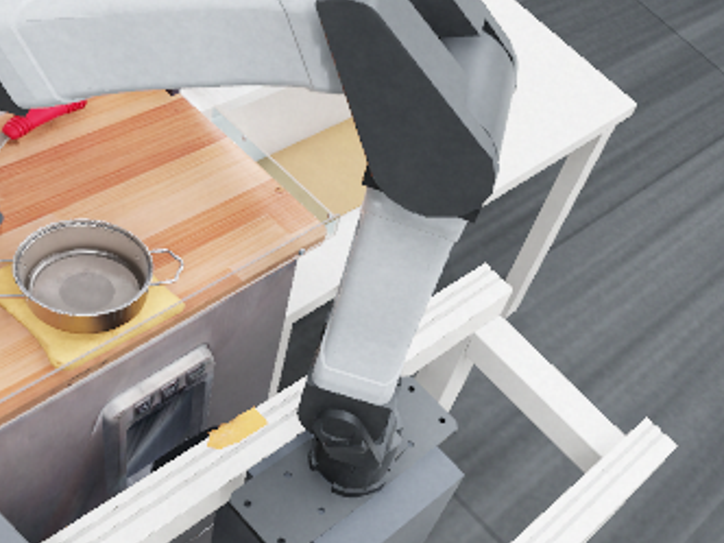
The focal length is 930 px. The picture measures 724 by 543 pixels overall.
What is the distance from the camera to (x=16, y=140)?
912 millimetres

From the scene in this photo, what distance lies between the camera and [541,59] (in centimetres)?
149.9

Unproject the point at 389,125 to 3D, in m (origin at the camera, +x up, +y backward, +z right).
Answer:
(0.067, -0.448, 0.014)

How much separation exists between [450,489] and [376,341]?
236 millimetres

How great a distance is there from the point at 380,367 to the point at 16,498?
440 millimetres

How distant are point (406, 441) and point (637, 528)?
101.3cm

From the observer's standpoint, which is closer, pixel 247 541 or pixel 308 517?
pixel 308 517

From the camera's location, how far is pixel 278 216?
36.11 inches

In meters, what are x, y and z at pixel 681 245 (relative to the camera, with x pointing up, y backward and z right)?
(0.065, -2.137, 0.754)

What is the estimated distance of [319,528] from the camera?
0.725m

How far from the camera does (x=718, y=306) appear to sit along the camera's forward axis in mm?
2035

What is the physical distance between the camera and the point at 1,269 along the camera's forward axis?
81.4 cm

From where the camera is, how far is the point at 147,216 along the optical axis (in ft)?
2.906

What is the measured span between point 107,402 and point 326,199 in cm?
42.6

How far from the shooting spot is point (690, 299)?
202.9 centimetres

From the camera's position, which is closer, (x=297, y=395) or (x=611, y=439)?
(x=297, y=395)
